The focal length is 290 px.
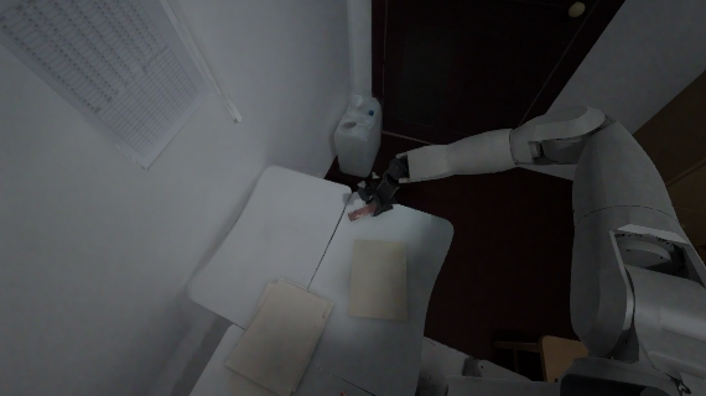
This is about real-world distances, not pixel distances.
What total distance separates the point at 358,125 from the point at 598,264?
4.826 ft

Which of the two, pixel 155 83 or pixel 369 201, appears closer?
pixel 155 83

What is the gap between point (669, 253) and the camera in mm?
394

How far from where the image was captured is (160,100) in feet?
2.23

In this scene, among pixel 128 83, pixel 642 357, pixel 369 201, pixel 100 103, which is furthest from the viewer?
pixel 369 201

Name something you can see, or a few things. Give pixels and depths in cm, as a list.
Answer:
- white plastic jerrycan (361, 157): 180.9 cm
- white grid chart (151, 82): 64.7 cm

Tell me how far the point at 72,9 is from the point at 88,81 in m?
0.12

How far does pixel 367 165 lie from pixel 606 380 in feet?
5.65

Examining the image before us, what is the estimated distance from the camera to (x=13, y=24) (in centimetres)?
42.0

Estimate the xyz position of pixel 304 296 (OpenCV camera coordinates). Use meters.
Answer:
(-0.162, 0.317, 0.922)

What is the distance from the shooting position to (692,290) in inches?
13.05

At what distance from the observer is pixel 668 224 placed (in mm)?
391

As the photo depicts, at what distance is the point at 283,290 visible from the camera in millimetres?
934

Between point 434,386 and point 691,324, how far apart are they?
75.8 centimetres

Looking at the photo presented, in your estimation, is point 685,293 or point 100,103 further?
point 100,103

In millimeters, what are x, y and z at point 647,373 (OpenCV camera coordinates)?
(284, 171, 296)

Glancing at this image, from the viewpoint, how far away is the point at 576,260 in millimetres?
443

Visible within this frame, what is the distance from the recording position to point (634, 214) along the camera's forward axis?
0.41 m
